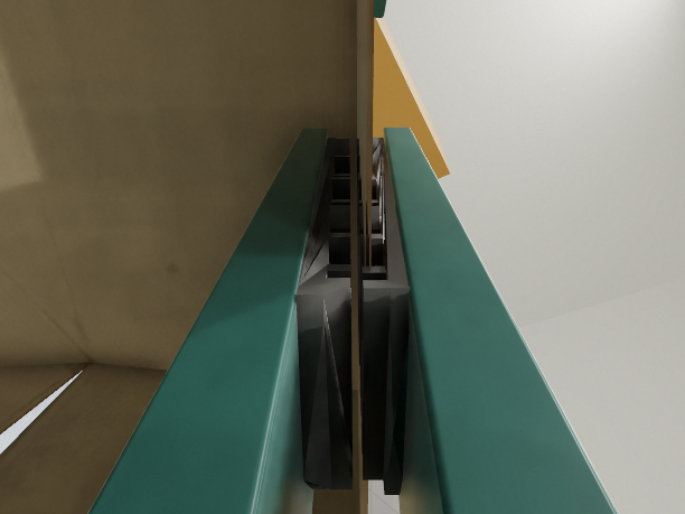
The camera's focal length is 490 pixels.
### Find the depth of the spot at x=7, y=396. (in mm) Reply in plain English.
The estimated depth of the spot at x=7, y=396 from the camera is 124 millimeters.

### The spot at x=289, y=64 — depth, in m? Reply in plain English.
The z-distance from the camera to the spot at x=289, y=64 is 0.085 meters.

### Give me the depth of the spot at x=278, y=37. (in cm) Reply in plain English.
The spot at x=278, y=37 lies at roughly 8.3 centimeters from the camera.

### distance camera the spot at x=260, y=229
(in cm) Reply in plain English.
The spot at x=260, y=229 sits 4.6 centimeters from the camera.

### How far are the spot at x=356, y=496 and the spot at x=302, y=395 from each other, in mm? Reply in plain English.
The 3D distance between the spot at x=356, y=496 and the spot at x=302, y=395 comes to 71 millimeters.

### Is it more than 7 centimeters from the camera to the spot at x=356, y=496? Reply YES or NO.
YES

